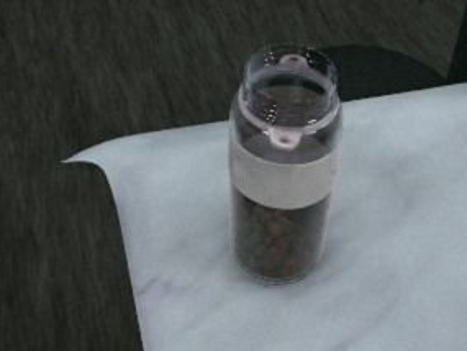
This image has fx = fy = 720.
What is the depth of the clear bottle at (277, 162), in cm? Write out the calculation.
Physical size ≈ 7.9 cm
Edge pixels: (228, 160), (337, 166)
Apparent size = √((337 - 228)² + (166 - 160)²) = 109 px
Distance = focal length · physical size / apparent size = 720 · 7.9 / 109 = 52.2 cm
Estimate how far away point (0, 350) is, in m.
1.302
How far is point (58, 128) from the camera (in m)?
1.719
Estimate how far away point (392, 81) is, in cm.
158.5
